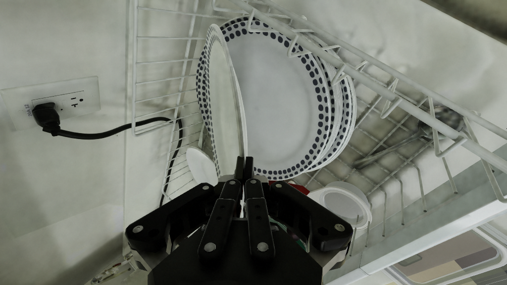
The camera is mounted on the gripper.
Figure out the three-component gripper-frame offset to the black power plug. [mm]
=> 295 to the left / 10 up / 121 forward
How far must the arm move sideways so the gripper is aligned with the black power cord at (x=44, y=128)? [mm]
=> 284 to the left
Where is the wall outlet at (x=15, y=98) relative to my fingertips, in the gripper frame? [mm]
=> 316 to the left / 34 up / 118 forward
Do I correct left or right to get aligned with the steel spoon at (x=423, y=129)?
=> right
